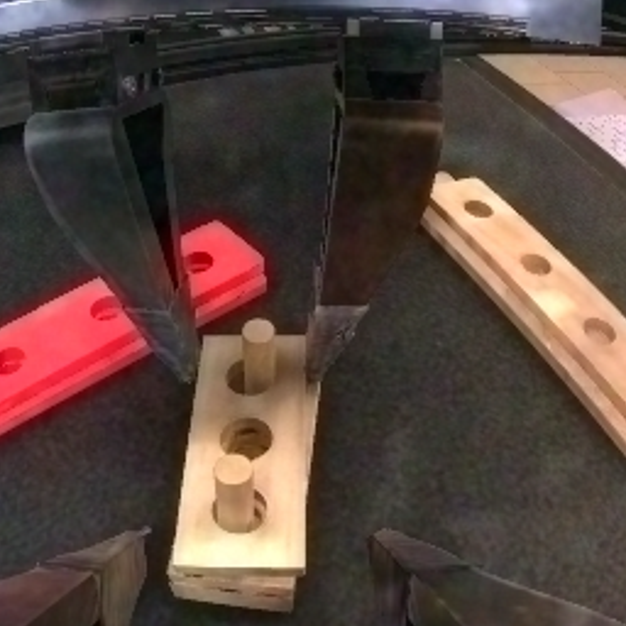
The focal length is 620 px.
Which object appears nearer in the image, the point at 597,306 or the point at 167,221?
the point at 167,221

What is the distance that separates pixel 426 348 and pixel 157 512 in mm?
99

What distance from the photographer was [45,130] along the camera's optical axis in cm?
11.1

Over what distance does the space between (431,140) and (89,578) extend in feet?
0.329

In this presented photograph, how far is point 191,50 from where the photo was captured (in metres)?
0.337

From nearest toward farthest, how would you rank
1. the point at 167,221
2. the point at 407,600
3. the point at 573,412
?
the point at 407,600 < the point at 167,221 < the point at 573,412

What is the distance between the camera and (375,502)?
0.521ft

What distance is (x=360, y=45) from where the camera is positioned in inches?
4.42

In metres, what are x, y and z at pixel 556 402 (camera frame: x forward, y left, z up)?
(0.185, -0.078, -0.028)

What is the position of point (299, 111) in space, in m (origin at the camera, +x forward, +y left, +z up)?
(0.319, 0.007, 0.108)

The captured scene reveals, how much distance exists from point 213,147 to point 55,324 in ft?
0.448

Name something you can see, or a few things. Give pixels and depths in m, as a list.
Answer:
- small block (228, 468): 0.121 m
- light wooden plank (482, 277): 0.218 m
- perforated block (64, 353): 0.177 m

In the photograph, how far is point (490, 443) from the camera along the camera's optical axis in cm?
17.3

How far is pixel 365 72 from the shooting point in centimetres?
11.5

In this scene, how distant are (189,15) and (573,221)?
7.98 inches

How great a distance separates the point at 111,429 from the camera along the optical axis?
17.2 centimetres

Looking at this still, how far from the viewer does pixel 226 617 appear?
134 mm
